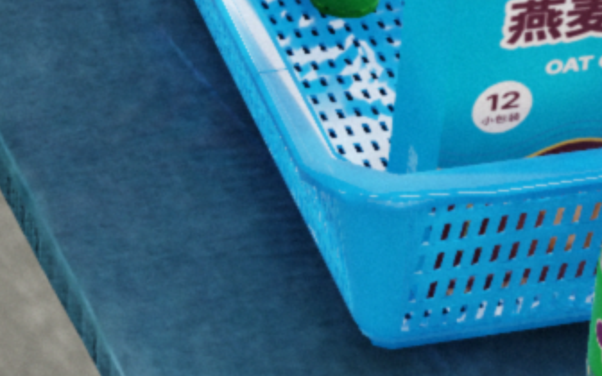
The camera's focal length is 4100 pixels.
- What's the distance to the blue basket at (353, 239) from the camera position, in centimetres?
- 155 centimeters
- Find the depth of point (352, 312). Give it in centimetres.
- 160 centimeters
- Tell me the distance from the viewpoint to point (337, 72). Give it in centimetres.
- 174 centimeters
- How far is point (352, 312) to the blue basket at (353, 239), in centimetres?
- 5 centimeters
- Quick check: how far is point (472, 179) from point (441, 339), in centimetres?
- 11 centimeters
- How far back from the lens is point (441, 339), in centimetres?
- 160 centimeters
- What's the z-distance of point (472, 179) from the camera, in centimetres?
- 152 centimeters
